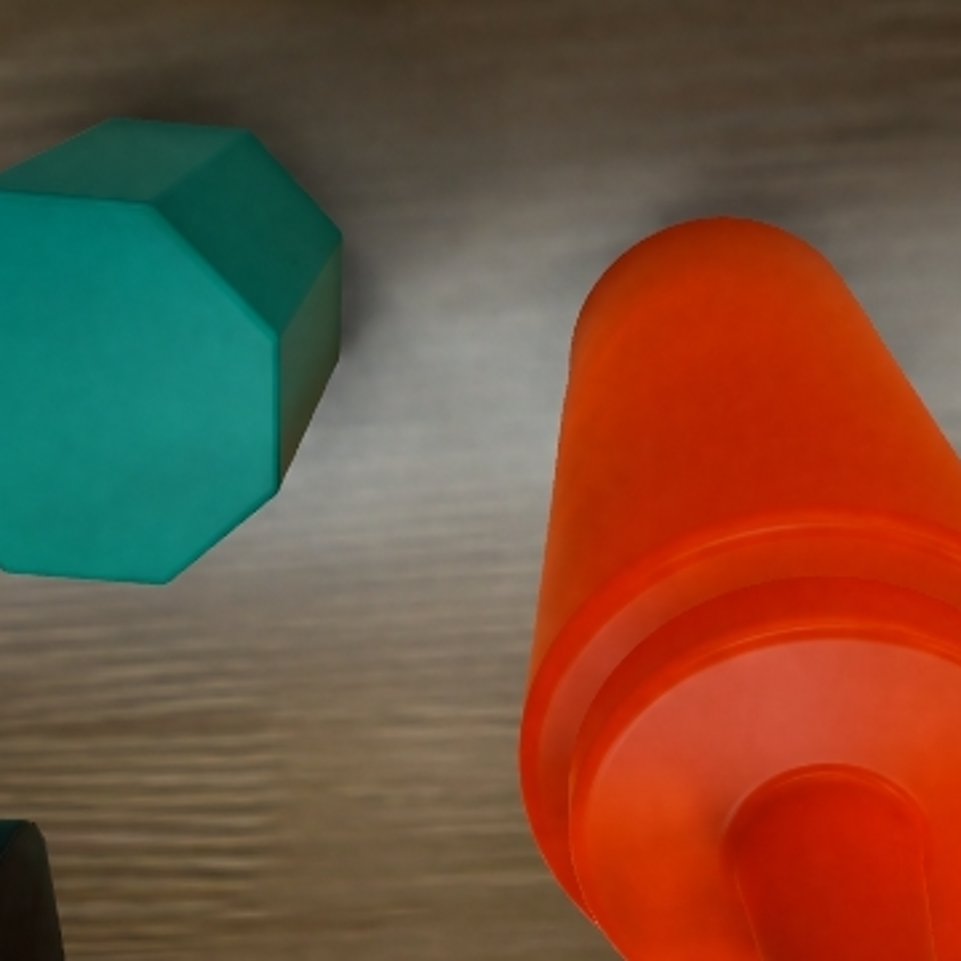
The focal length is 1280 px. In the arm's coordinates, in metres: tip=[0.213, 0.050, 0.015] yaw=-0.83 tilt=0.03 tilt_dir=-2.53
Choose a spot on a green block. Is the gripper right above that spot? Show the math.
Green block: at (78, 364)
Going straight down, the gripper lands at: (666, 409)
Error right in the picture ~ -0.057 m
Error up in the picture ~ 0.019 m
Picture right, in the arm's axes = (cos(yaw), sin(yaw)) = (cos(-0.83), sin(-0.83)) = (0.675, -0.738)
Picture up, in the arm's axes = (-sin(yaw), cos(yaw)) = (0.738, 0.675)
Move = error right * picture right + error up * picture up = -0.057 * (0.675, -0.738) + 0.019 * (0.738, 0.675) = (-0.024, 0.055) m
Target = tip + move = (0.213, 0.050) + (-0.024, 0.055) = (0.189, 0.105) m
Length of the move = sqrt((-0.024)**2 + 0.055**2) = 0.060 m
Lined up (within 0.02 m)? 0.060 >= 0.02, so no
